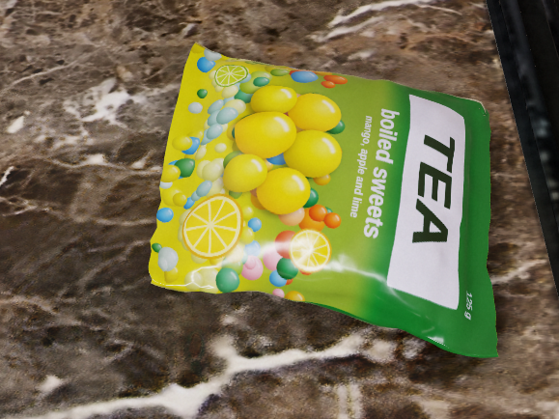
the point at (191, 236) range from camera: 303 millimeters
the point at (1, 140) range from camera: 366 millimeters
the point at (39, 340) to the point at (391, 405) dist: 154 millimeters
